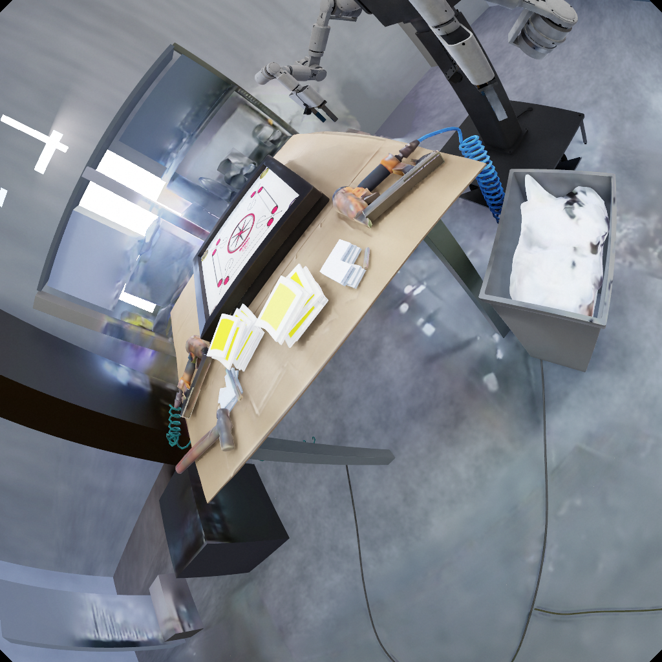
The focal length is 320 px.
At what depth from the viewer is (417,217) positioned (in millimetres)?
522

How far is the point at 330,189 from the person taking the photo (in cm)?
74.3

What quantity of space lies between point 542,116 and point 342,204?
1.139 meters

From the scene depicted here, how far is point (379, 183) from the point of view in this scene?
1.972 ft

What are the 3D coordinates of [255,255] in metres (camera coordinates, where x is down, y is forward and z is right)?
(-0.184, 0.737, -0.182)

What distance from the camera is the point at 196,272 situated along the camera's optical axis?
1043 millimetres

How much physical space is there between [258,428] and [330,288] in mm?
322

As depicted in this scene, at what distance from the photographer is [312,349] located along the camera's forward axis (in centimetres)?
59.1

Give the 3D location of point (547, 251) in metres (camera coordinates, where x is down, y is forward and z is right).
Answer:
(-0.178, 0.577, 0.484)

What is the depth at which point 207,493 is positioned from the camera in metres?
0.674

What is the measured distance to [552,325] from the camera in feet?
1.927

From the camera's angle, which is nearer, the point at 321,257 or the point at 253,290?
the point at 321,257

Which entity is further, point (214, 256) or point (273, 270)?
point (214, 256)

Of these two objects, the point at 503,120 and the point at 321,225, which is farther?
the point at 503,120

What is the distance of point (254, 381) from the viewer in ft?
2.229

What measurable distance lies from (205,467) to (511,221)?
0.988 m

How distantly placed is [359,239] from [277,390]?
0.341m

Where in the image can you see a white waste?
(551, 258)

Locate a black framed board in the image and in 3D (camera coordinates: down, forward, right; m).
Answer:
[266, 207], at (-0.354, 0.852, -0.187)
